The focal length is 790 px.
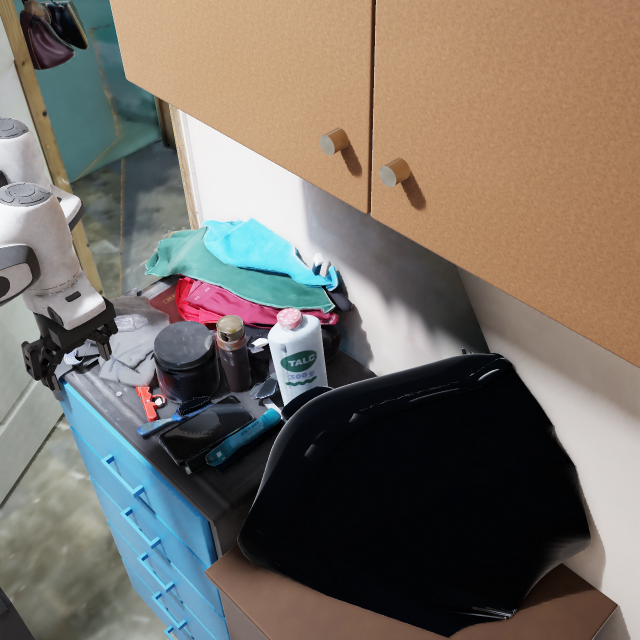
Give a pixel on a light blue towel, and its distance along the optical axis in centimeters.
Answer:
(219,240), 170.7 centimeters

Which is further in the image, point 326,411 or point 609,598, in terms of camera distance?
point 609,598

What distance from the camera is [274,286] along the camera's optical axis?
63.06 inches

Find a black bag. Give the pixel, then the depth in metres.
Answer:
(428, 476), 1.292 metres

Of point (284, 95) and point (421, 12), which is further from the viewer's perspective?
point (284, 95)

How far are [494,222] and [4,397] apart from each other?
2.20 metres

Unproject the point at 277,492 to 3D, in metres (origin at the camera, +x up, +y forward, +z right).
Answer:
(-0.293, 1.334, -0.073)

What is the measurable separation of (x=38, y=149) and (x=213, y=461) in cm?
61.8

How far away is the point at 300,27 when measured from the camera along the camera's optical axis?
83.7cm

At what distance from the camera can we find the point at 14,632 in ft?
4.37

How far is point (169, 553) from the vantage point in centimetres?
174.9

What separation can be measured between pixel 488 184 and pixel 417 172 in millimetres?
91

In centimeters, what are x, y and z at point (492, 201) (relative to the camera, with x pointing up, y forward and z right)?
(11.5, 76.5, 16.8)

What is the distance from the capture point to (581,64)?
621mm

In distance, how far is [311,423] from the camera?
1.28 m

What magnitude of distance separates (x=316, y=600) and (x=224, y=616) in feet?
1.21

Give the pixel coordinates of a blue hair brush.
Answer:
[149, 428]

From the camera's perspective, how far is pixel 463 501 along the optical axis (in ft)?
4.27

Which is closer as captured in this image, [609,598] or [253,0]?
[253,0]

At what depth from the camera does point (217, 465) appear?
144.0cm
